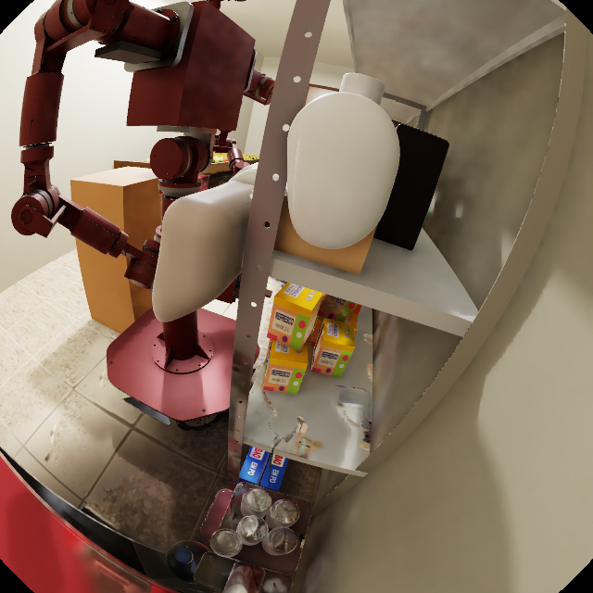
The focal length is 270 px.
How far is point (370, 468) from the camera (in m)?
0.463
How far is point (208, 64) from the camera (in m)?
0.426
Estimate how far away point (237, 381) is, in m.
0.400
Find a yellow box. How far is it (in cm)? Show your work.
Position in the image: (331, 343)
Edges: (327, 375), (340, 321)
Size in pixels = sqrt((340 - 327)^2 + (375 - 321)^2) = 56 px
Actual size: about 14.7 cm
Depth = focal length * actual size / size in pixels = 270 * 14.7 / 56 = 70.9 cm
